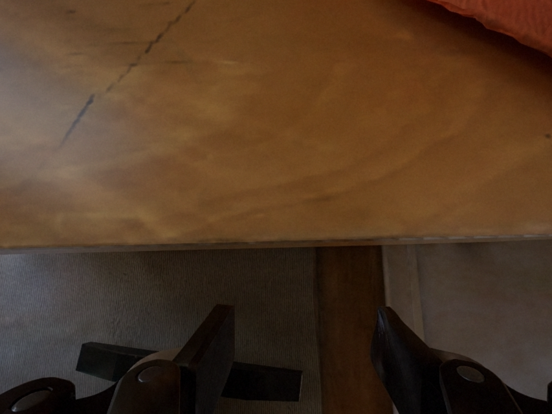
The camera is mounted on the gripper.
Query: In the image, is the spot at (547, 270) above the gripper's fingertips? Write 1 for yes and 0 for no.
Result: 1
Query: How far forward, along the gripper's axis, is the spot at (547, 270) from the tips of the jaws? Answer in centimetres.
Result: 21.4 centimetres
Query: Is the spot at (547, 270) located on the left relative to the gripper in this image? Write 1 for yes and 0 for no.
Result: 0
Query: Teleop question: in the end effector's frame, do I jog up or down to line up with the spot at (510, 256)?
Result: Down
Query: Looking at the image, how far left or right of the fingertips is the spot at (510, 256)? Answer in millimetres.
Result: Right by 324 millimetres
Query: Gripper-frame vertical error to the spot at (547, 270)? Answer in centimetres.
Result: Down by 3.7 centimetres
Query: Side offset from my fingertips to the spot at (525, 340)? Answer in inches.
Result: Right by 12.8 inches
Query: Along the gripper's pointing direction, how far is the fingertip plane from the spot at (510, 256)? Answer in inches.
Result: 10.6 inches
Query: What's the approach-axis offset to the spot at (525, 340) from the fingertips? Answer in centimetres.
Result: 24.4 centimetres
